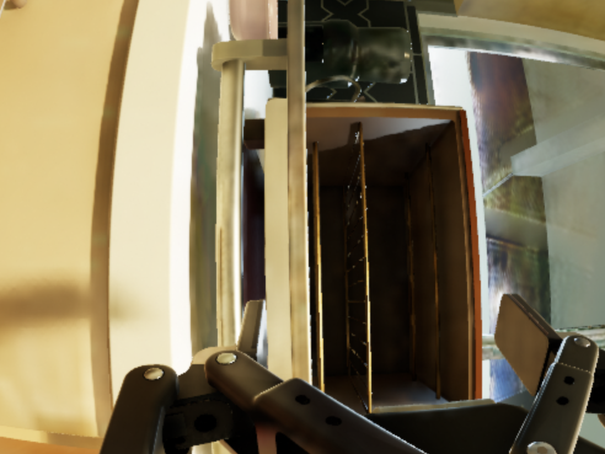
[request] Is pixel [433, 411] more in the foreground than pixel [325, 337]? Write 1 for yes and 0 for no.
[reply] 1
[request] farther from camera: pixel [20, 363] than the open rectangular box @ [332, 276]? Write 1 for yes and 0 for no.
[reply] 0
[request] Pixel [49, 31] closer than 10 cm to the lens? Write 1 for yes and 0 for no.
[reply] 0
